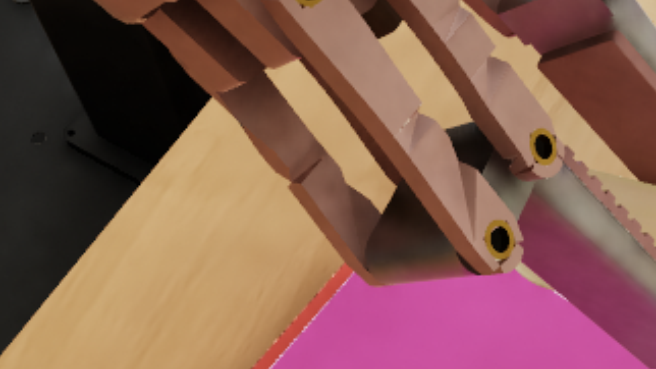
Along the viewing direction, how far away is pixel (1, 306)?
a: 200 mm
b: 810 mm
c: 402 mm
b
Looking at this photo, what's the depth of pixel (278, 168)?
a: 73 mm
b: 165 mm
c: 48 mm
d: 109 mm
b
Range to pixel (654, 286)?
a: 317 mm
b: 177 mm
c: 568 mm
d: 99 mm
b
Which sits further from the lens, pixel (585, 235) or pixel (648, 168)?
a: pixel (648, 168)
b: pixel (585, 235)
a
How far does the camera sit from pixel (634, 333)?
a: 1242 mm
b: 192 mm
c: 358 mm
d: 667 mm
b
Find the distance between pixel (7, 312) and the camera.
a: 807 mm
b: 408 mm
a
